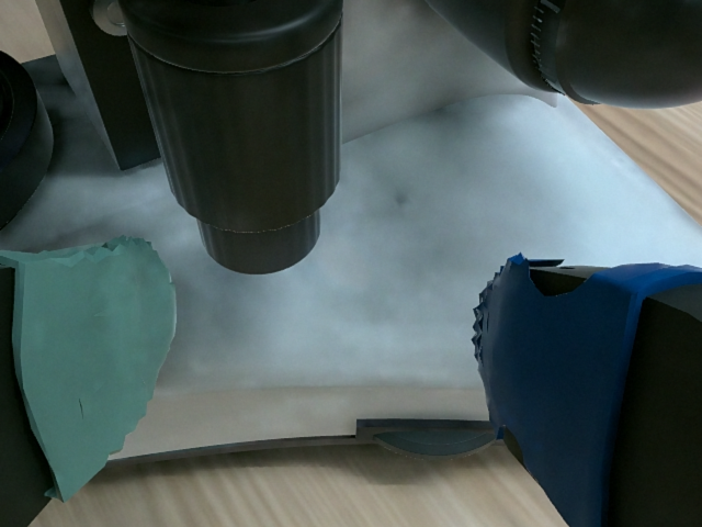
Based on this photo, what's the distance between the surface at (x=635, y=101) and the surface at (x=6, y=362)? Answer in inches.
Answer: Somewhere around 3.7 in.
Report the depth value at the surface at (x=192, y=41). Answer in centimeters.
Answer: The depth is 7.2 cm.
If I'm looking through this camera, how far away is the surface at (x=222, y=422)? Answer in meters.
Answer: 0.159 m, roughly.
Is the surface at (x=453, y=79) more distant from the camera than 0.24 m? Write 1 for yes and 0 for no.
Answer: 0
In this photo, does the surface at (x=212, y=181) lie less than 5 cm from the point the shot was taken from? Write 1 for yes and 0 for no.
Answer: 0
